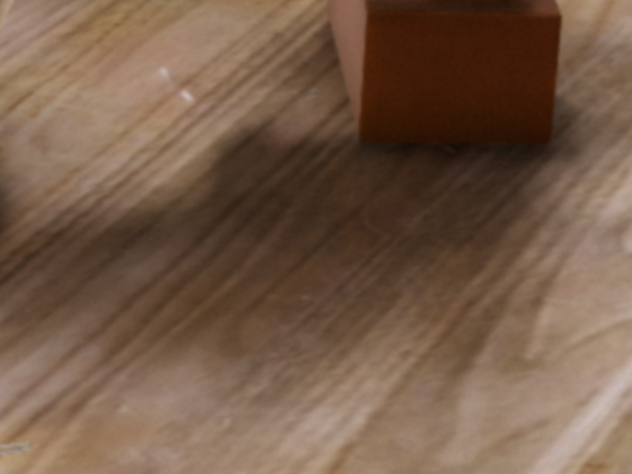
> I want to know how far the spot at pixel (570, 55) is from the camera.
The camera's distance to the spot at pixel (570, 55) comes out to 1103 mm.
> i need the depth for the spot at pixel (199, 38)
The distance from the camera to the spot at pixel (199, 38) is 1100 mm.
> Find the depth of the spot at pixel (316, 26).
The camera sees the spot at pixel (316, 26) at a depth of 1113 mm.
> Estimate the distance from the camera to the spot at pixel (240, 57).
The scene depth at the spot at pixel (240, 57) is 1088 mm.
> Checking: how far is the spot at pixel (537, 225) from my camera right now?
Measured from the camera, the spot at pixel (537, 225) is 993 mm away.
